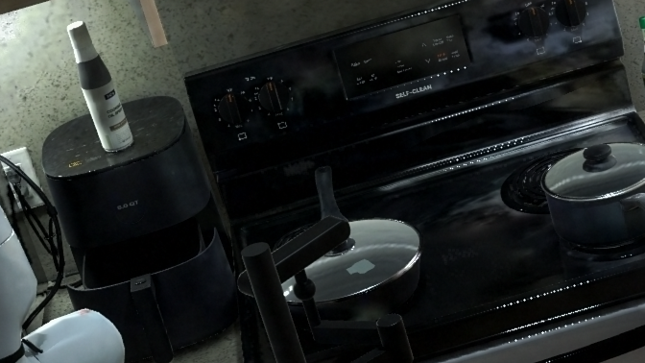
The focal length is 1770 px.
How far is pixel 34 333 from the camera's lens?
225.7 centimetres

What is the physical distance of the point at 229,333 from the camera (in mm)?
2938

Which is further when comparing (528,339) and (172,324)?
(172,324)

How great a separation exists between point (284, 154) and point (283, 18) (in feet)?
0.793

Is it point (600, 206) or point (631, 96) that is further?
point (631, 96)

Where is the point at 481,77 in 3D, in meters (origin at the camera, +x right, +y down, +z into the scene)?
(0.278, -0.182, 3.091)

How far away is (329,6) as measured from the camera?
10.420 feet

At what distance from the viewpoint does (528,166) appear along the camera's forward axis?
3056mm

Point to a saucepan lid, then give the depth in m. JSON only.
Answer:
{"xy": [604, 166], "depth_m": 2.730}

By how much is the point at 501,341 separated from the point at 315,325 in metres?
0.468

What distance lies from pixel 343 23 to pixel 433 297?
25.71 inches

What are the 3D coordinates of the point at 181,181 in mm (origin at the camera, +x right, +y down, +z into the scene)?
(-237, 1, 2993)

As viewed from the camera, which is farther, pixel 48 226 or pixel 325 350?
pixel 48 226

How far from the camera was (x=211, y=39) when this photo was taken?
3.181 metres

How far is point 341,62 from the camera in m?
3.089

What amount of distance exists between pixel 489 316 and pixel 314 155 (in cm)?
62.0

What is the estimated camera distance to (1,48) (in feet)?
10.353

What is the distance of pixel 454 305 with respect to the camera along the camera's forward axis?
270.8 cm
